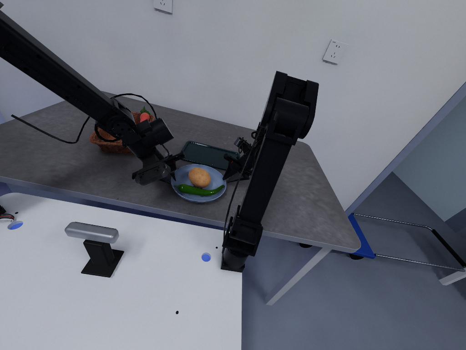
How much is the width of the yellowish-brown oval produce located at x=196, y=177?
Options: 7 inches | 3 inches | 1 inch | 2 inches
Answer:
3 inches
